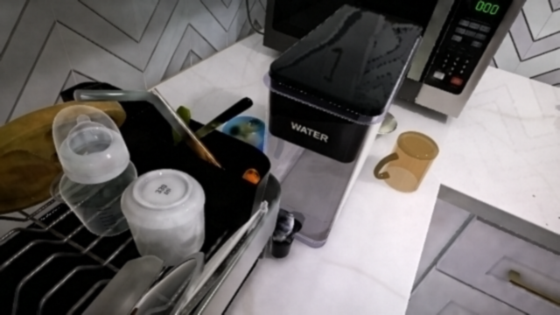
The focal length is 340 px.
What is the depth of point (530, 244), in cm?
63.2
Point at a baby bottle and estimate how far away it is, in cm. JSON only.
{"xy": [101, 201], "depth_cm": 35.2}
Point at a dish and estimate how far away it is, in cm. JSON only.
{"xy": [121, 291], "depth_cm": 26.9}
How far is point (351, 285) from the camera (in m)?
0.46
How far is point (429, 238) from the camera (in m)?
0.78
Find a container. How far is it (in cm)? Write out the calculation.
Position in the image: (342, 59)
Edges: (305, 36), (402, 74)
Size in the image = sqrt((402 - 305)^2 + (74 - 36)^2) = 104 px
Real size: about 12.8 cm
Depth = focal length * real size / size in the image = 340 * 12.8 / 104 = 41.8 cm
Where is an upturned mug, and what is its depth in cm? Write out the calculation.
Position in the image: (148, 199)
Edges: (131, 231), (204, 201)
Size in the image = sqrt((204 - 131)^2 + (231 - 201)^2) = 79 px
Real size: about 8.0 cm
Depth = focal length * real size / size in the image = 340 * 8.0 / 79 = 34.4 cm
